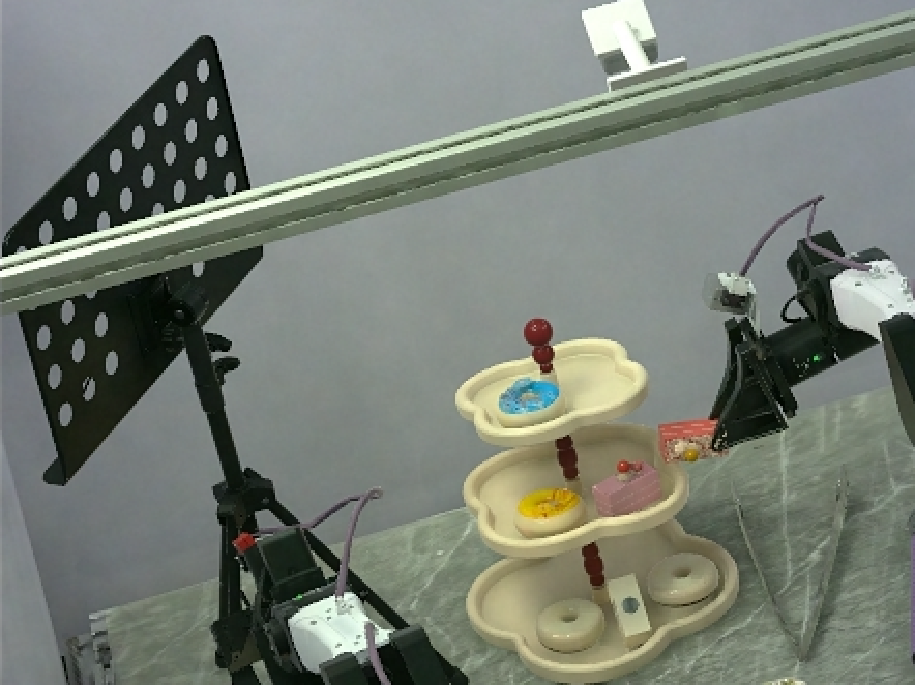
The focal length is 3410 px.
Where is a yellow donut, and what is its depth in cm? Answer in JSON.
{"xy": [562, 514], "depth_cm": 340.8}
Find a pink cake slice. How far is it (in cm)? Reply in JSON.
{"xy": [628, 481], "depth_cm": 342.7}
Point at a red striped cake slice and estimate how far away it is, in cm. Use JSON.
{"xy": [680, 441], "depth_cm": 342.0}
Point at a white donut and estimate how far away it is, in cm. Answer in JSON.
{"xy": [688, 584], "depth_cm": 349.3}
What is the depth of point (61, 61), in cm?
346.2
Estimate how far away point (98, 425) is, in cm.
316.0
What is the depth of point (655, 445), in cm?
353.4
